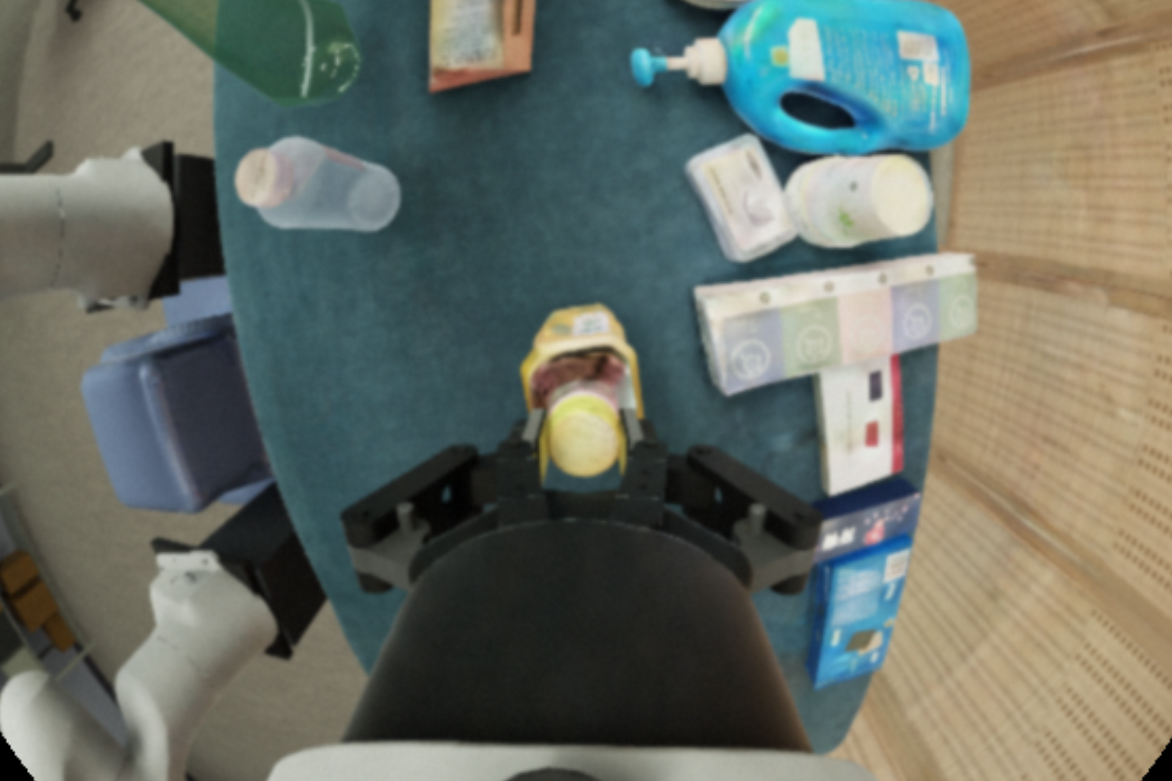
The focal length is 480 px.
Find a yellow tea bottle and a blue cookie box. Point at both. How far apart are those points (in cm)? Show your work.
Yellow tea bottle: pixel (578, 365), depth ≈ 23.1 cm
Blue cookie box: pixel (857, 583), depth ≈ 40.2 cm
Gap in the image plane ≈ 36.4 cm
Depth gap = 40.2 − 23.1 = 17.1 cm
Distance = √(gap in the image plane² + depth gap²) = √(36.4² + 17.1²) = 40.2 cm
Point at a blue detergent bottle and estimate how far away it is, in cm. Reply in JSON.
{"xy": [904, 83], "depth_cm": 27.9}
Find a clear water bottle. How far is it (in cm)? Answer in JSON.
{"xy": [369, 202], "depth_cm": 30.8}
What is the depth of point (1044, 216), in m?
0.634
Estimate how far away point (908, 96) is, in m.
0.283
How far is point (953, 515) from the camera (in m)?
0.818
